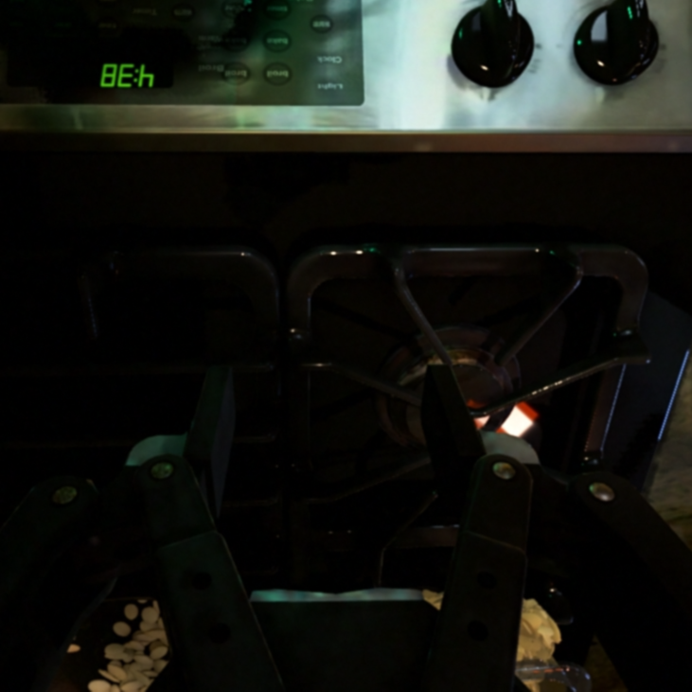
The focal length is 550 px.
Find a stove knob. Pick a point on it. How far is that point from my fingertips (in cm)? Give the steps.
Where the fingertips would meet: at (327, 380), depth ≈ 16.3 cm
Stove knob: at (484, 38), depth ≈ 31.2 cm
Ahead = object depth - fingertip depth = 31.2 - 16.3 = 14.9 cm
Right of the fingertips ≈ 9.4 cm
Down from the fingertips ≈ -18.1 cm
Distance = √(ahead² + right² + down²) = √(14.9² + 9.4² + (-18.1)²) = 25.3 cm
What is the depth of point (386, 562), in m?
0.467
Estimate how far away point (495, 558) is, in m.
0.092
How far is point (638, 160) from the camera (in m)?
0.335
